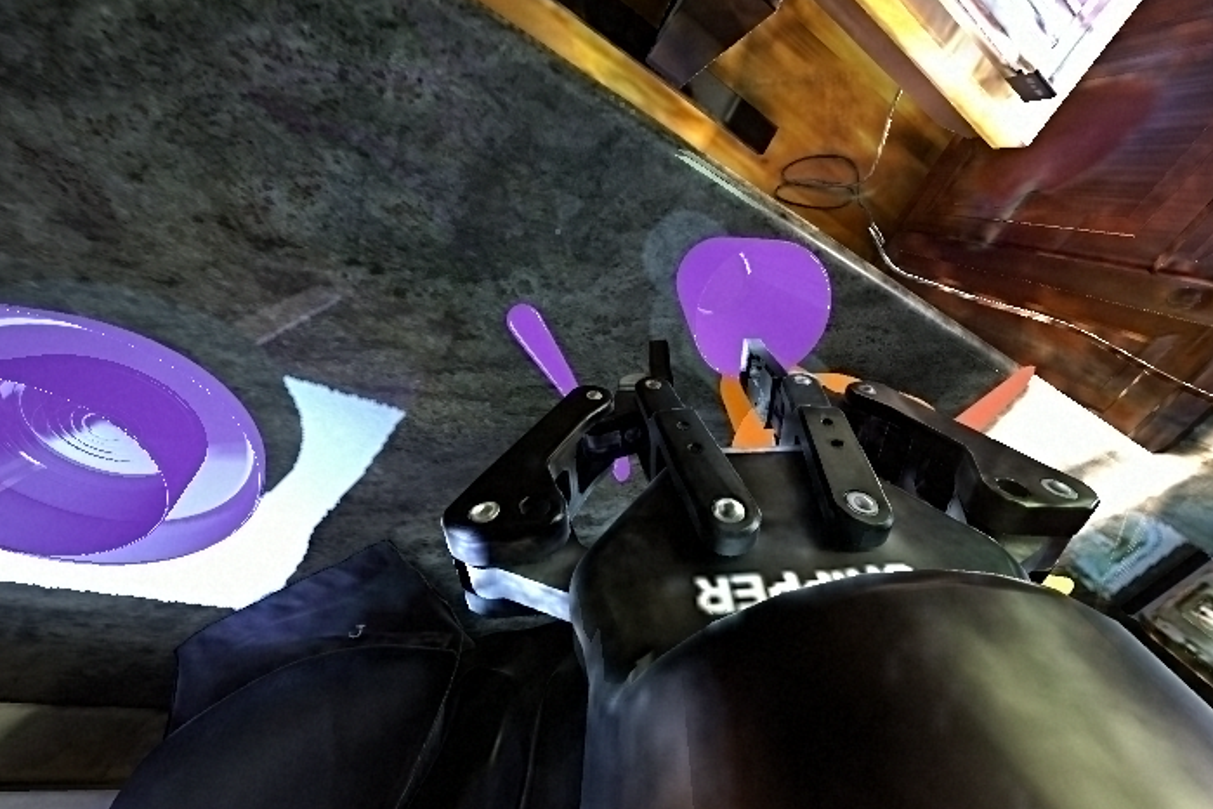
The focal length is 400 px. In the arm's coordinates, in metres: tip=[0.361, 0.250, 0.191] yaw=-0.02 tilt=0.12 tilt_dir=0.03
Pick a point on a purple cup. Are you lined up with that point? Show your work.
Purple cup: at (788, 276)
Spot straight below the gripper: (653, 288)
Error right in the picture ≈ 0.075 m
Error up in the picture ≈ 0.017 m
Picture right, in the arm's axes = (cos(yaw), sin(yaw)) = (cos(-0.02), sin(-0.02)) = (1.000, -0.020)
Picture up, in the arm's axes = (-sin(yaw), cos(yaw)) = (0.020, 1.000)
Move = error right × picture right + error up × picture up = 0.075 × (1.000, -0.020) + 0.017 × (0.020, 1.000) = (0.075, 0.016) m
Goal = tip + move = (0.361, 0.250) + (0.075, 0.016) = (0.436, 0.266) m
Length of the move = √(0.075² + 0.016²) = 0.077 m
Lined up (within 0.02 m)? 0.077 ≥ 0.02, so no
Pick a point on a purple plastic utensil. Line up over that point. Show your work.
Purple plastic utensil: at (552, 358)
Spot straight below the gripper: (653, 288)
Error right in the picture ≈ -0.073 m
Error up in the picture ≈ -0.046 m
Picture right, in the arm's axes = (cos(yaw), sin(yaw)) = (cos(-0.02), sin(-0.02)) = (1.000, -0.020)
Picture up, in the arm's axes = (-sin(yaw), cos(yaw)) = (0.020, 1.000)
Move = error right × picture right + error up × picture up = -0.073 × (1.000, -0.020) + (-0.046) × (0.020, 1.000) = (-0.074, -0.045) m
Goal = tip + move = (0.361, 0.250) + (-0.074, -0.045) = (0.287, 0.205) m
Length of the move = √((-0.074)² + (-0.045)²) = 0.087 m
Lined up already (within 0.02 m)? 0.087 ≥ 0.02, so no
